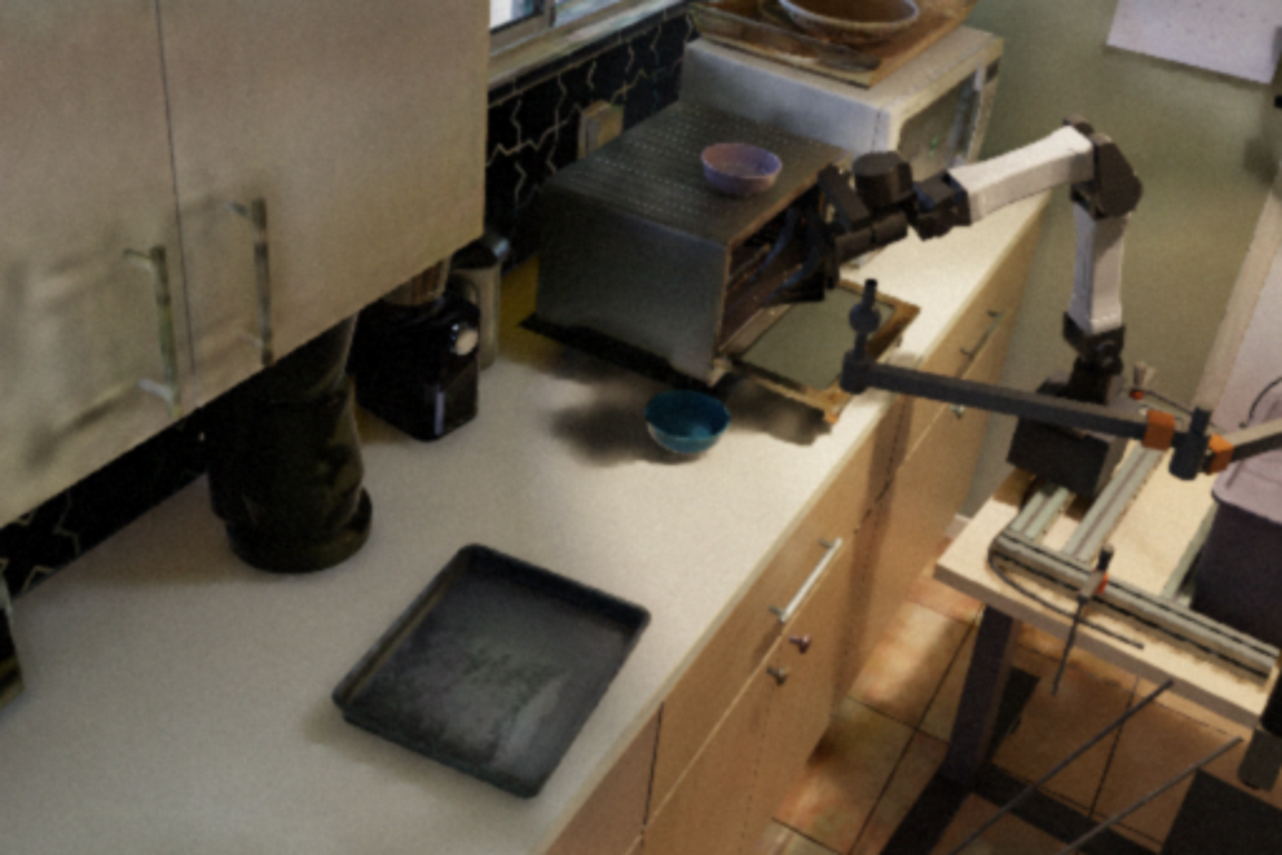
- How wide should I open the fingers to get around the teal bowl at pixel (702, 413)? Answer in a sentence.
- The estimated width of the teal bowl at pixel (702, 413) is 0.4 ft.
- Estimate how far from the lens the black baking tray at pixel (516, 697) is. Answer in a sentence.
- The distance from the camera to the black baking tray at pixel (516, 697) is 4.7 ft.
- what is distance of the teal bowl at pixel (702, 413) to the camera
Answer in a sentence.
- In camera coordinates, the teal bowl at pixel (702, 413) has a depth of 6.2 ft.
